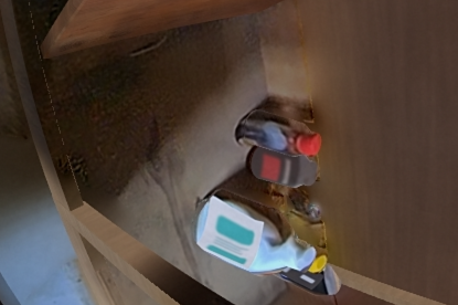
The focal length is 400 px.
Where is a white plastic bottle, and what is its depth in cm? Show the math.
Pixel: (221, 230)
Opposite edges: (232, 265), (259, 202)
Span in the image = sqrt((259 - 232)^2 + (265 - 202)^2) = 69 px
True span ≈ 11.6 cm
Depth = focal length * true span / span in the image = 400 * 11.6 / 69 = 67.2 cm
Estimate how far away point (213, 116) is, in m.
0.69
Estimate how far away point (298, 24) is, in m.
0.68
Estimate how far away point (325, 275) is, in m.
0.73
